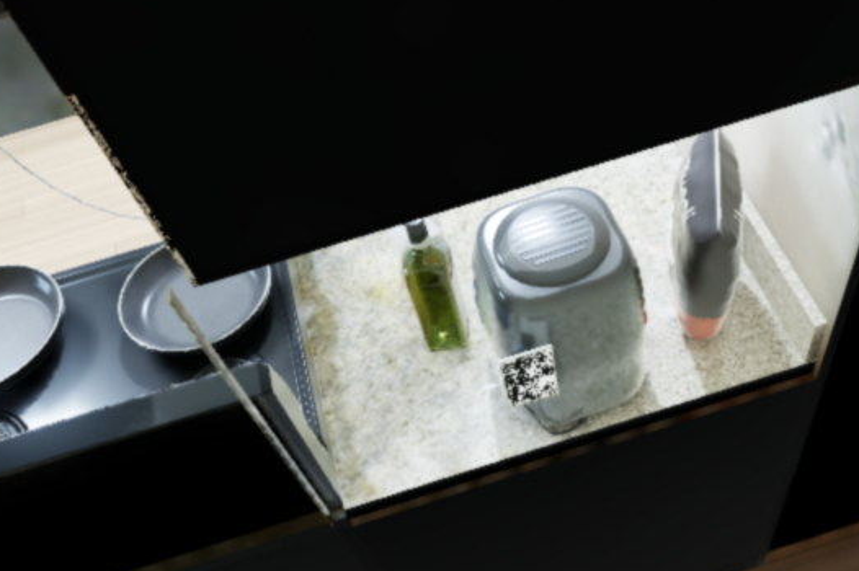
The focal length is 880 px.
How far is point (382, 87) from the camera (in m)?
0.786
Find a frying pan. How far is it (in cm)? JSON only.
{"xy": [18, 320], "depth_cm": 163.7}
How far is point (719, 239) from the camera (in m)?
1.235
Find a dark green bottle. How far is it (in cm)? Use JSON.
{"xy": [420, 268], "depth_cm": 136.4}
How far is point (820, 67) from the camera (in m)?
0.911
